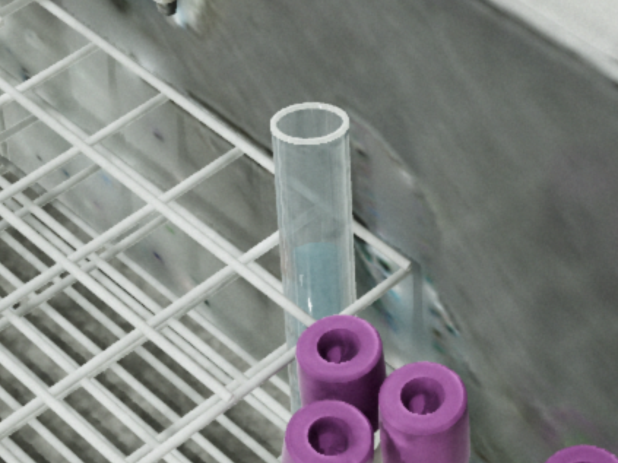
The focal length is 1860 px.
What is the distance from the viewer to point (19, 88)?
0.41m

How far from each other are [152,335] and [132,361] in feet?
0.32

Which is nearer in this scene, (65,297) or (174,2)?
(174,2)

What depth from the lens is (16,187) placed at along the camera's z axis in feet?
1.26

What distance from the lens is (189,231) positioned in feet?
1.23

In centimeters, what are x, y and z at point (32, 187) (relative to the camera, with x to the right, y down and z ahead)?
(-7.2, -1.1, 48.3)

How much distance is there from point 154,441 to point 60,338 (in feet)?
0.27

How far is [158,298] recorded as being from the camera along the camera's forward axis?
0.46 m

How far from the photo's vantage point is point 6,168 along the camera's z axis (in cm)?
48.9

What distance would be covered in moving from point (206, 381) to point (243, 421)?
92 millimetres

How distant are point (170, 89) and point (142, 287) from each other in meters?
0.08

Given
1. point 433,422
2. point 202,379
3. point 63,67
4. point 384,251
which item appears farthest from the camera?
point 63,67

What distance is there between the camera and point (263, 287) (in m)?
0.36

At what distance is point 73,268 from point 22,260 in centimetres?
10.9

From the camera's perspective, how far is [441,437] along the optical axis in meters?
0.33

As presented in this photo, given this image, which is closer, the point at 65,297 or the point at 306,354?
the point at 306,354

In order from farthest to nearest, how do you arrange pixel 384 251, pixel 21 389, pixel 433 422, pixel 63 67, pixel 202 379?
1. pixel 21 389
2. pixel 63 67
3. pixel 384 251
4. pixel 202 379
5. pixel 433 422

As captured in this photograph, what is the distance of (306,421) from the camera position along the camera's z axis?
326 millimetres

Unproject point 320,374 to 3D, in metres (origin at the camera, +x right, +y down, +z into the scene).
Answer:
(0.002, 0.026, 0.333)

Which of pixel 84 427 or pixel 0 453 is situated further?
pixel 0 453

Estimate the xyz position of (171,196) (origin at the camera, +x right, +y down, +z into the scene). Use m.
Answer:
(-0.028, -0.007, 0.383)

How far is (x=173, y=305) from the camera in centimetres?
36.1
